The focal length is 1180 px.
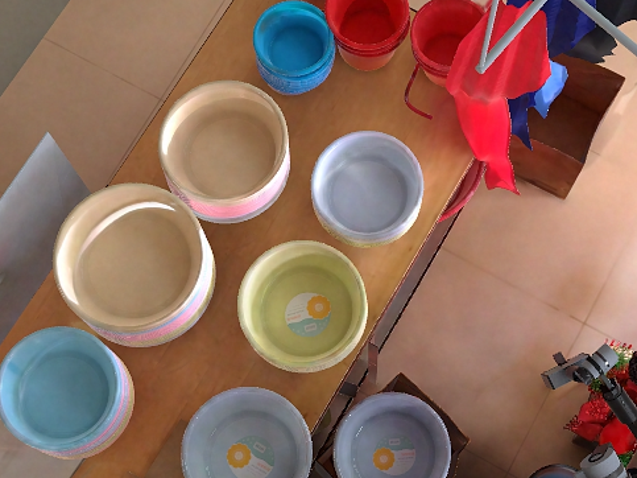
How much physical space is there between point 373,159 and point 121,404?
1.033m

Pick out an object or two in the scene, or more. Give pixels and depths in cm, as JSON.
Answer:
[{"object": "light green basin", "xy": [302, 313], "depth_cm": 345.6}, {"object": "small grey blue basin", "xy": [369, 197], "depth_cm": 353.8}]

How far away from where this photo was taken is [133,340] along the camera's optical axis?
10.884 ft

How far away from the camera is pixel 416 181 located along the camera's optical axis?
3450mm

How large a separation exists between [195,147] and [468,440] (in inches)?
49.29

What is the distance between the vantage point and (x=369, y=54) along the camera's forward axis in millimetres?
3531

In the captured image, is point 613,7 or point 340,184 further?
point 340,184

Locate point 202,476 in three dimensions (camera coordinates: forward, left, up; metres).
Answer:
(3.375, 0.329, -0.671)

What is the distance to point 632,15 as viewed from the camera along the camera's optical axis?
10.628ft

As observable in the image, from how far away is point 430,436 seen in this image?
3.766m

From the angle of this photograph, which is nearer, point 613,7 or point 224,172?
point 613,7

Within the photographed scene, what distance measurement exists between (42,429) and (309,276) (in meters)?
0.862

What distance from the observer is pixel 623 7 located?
10.462ft

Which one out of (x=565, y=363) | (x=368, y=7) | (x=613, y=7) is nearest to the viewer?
(x=613, y=7)

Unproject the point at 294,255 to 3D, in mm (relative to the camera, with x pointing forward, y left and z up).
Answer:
(3429, 69, -48)

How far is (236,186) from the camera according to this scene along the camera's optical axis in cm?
345.7

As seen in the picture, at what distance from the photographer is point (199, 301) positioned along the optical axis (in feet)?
10.924

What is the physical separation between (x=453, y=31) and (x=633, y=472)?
1.451 metres
